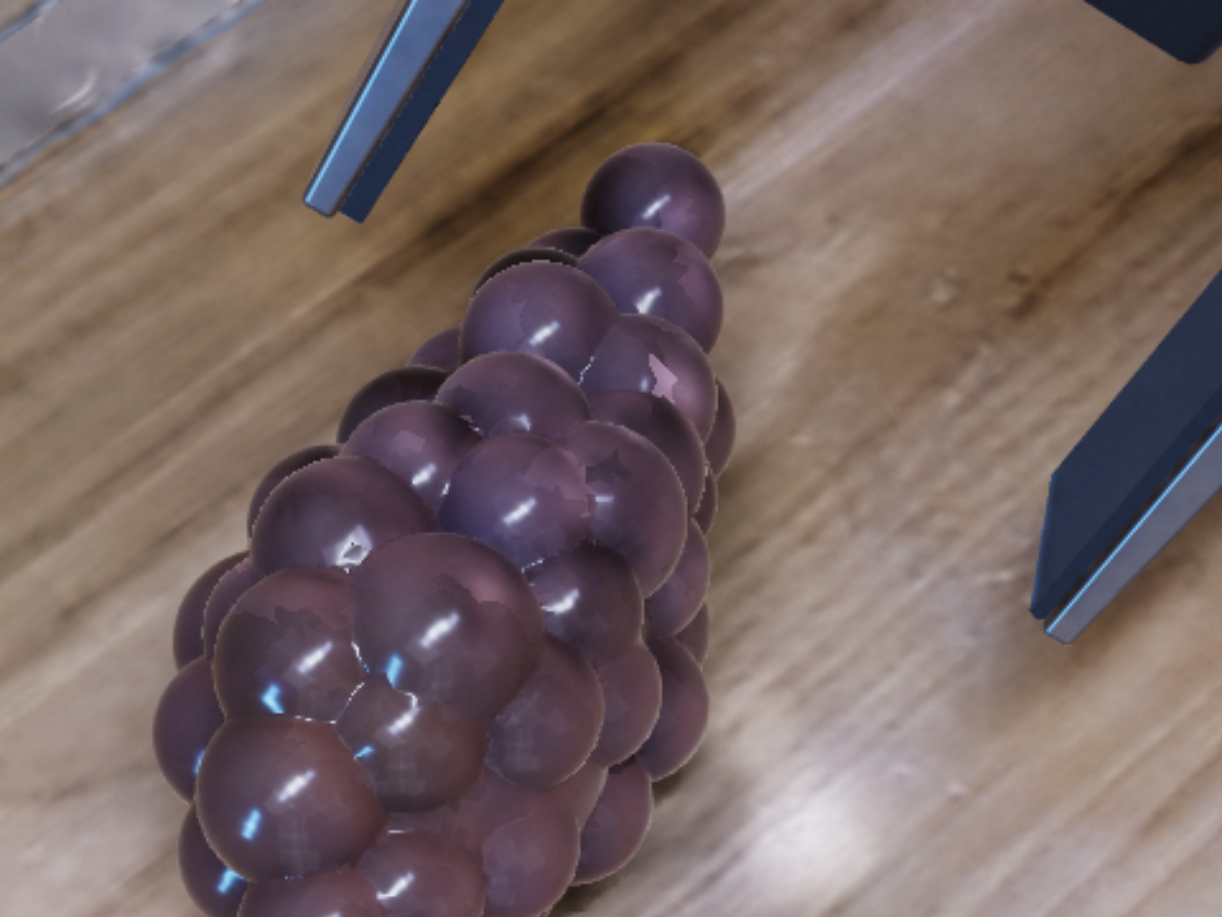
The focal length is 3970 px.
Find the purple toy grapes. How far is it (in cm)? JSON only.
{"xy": [439, 686], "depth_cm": 46.2}
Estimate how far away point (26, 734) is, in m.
0.53
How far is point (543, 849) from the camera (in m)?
0.48
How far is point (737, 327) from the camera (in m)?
0.57
